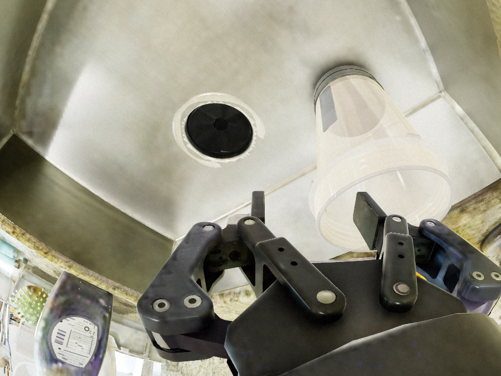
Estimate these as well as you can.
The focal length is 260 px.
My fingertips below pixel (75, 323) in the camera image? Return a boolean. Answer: False.
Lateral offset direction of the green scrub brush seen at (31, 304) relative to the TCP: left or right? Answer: Pretty sure it's left.
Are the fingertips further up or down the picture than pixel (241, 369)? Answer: In the picture, the fingertips appear further up.
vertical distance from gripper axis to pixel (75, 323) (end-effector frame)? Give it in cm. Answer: Roughly 22.0cm down.
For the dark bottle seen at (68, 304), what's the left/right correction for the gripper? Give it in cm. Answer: About 31.7cm to the left.
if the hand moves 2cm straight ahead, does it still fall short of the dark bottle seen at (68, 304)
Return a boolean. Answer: True
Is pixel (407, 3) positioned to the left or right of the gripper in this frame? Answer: Pixel (407, 3)? right.
